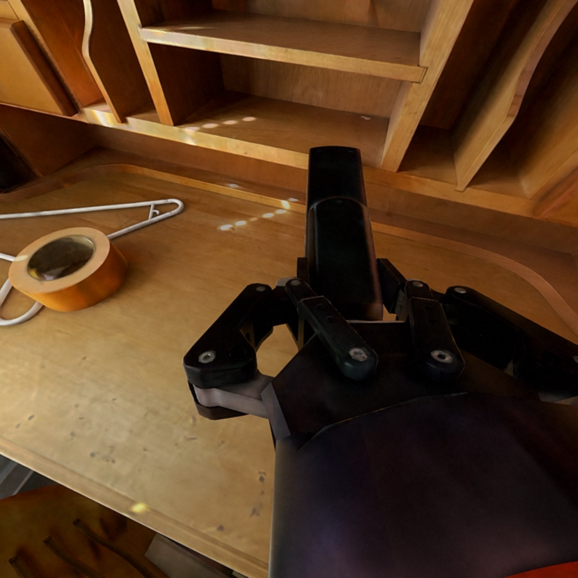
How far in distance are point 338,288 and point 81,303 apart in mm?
353

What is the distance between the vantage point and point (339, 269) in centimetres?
14.9

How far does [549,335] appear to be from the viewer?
85 millimetres

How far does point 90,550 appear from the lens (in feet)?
1.050

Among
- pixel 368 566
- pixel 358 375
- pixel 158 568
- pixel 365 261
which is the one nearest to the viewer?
pixel 368 566

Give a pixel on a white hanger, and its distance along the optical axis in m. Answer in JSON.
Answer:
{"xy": [163, 216], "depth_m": 0.423}

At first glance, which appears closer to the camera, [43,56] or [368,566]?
[368,566]

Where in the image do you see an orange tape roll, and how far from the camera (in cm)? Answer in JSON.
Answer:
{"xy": [54, 255], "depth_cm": 33.5}

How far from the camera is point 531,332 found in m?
0.086

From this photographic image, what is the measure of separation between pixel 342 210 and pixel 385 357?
5.09 inches

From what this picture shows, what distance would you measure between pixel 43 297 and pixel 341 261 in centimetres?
36.3

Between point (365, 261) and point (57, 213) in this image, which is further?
point (57, 213)

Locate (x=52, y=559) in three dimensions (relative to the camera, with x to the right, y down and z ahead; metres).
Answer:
(-0.298, 0.340, 0.293)

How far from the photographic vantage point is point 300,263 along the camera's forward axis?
0.149 meters

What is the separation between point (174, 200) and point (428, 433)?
1.692 ft

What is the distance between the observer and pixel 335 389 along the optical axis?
6.8 cm

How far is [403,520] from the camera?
0.093ft

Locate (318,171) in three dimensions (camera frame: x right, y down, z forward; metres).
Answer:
(0.027, -0.108, 0.215)

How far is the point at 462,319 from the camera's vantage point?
0.399ft
